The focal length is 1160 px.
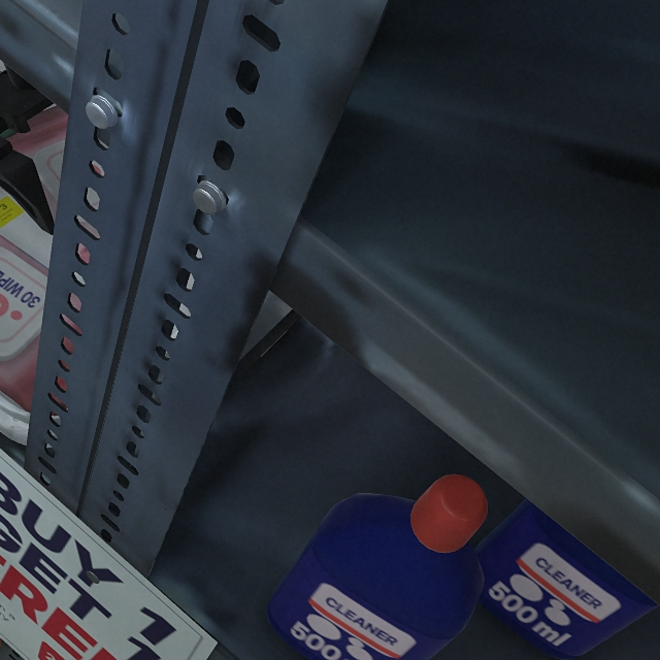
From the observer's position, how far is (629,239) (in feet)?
1.44

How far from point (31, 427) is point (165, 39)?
32.6cm

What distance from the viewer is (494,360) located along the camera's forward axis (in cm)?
39.2

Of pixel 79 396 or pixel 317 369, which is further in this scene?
pixel 317 369

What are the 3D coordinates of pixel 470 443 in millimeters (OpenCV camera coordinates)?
(51, 41, 416)

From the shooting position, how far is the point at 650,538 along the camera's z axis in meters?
0.39

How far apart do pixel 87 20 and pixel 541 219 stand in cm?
17.9

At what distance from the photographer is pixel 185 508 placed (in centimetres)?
74.1

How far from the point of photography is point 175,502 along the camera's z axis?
0.59 m

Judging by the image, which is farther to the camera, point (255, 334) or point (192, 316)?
point (255, 334)

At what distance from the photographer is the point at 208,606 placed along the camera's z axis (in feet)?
2.33

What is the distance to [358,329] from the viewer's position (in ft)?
1.36

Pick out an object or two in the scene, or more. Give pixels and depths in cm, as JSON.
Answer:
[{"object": "blue cleaner bottle", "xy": [339, 583], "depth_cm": 61.7}]

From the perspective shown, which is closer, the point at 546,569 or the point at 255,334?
the point at 546,569

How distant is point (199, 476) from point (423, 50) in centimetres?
37.8

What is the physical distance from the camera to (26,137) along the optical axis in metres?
0.83

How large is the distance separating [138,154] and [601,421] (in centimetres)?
19.2

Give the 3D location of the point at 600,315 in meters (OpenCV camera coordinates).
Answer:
(0.097, -0.005, 0.416)
